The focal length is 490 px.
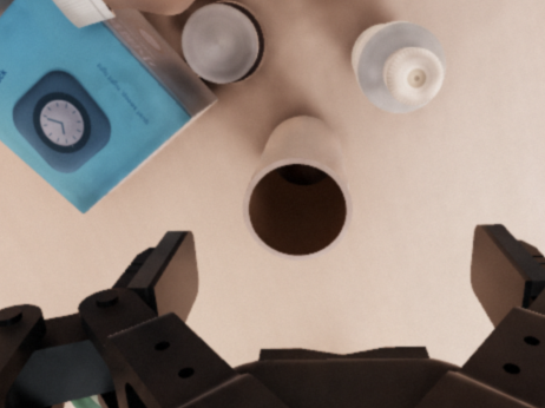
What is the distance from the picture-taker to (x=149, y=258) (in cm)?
13.0

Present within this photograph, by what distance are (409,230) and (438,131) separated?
6.4cm

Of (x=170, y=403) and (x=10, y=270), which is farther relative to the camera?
(x=10, y=270)

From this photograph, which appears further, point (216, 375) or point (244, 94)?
point (244, 94)

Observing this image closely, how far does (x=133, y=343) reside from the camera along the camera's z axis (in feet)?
0.280

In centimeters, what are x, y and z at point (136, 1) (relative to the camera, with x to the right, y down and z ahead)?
(-5.2, -7.7, 19.1)

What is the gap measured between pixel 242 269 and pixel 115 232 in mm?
84

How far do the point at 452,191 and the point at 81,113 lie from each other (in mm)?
207

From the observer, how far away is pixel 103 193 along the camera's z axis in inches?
9.44

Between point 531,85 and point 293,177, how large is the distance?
0.477ft

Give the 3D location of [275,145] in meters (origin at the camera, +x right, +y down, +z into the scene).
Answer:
(0.002, -0.027, 0.226)

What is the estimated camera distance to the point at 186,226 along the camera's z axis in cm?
31.3

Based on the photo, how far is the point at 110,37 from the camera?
0.704 ft

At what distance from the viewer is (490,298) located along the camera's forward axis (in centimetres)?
13.1

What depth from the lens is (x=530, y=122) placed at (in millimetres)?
272

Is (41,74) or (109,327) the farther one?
(41,74)

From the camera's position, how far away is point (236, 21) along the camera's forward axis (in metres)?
0.239
